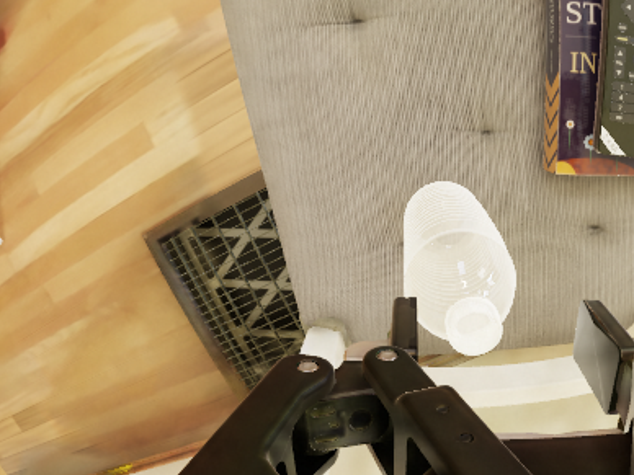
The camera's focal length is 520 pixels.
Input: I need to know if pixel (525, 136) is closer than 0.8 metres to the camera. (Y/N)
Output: Y
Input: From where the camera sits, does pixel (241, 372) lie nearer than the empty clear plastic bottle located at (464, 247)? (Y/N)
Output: N
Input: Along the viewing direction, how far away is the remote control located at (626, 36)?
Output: In camera coordinates, the remote control located at (626, 36) has a depth of 29.3 centimetres.
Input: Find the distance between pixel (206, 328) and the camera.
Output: Measured from the camera, pixel (206, 328) is 105.1 centimetres away.
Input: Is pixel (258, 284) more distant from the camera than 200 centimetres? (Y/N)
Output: N
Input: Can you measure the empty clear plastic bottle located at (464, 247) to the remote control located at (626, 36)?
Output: The segment joining the empty clear plastic bottle located at (464, 247) and the remote control located at (626, 36) has a length of 20.2 centimetres.
